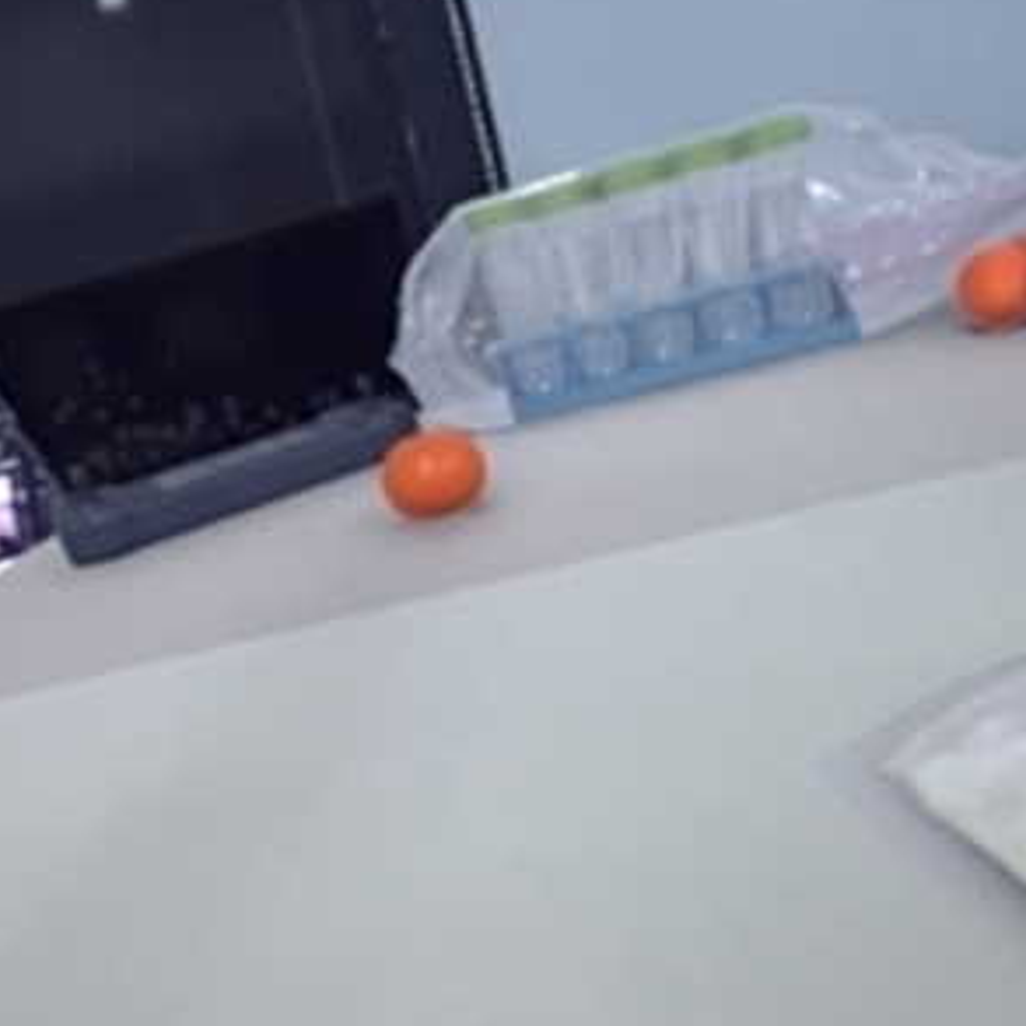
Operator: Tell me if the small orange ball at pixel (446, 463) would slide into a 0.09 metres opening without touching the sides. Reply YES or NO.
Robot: YES
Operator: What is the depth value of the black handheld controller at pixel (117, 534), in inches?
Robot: approx. 19.0 inches
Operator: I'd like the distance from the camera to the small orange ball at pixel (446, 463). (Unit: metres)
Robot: approx. 0.373 metres
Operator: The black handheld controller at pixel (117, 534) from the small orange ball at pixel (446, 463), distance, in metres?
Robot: approx. 0.200 metres
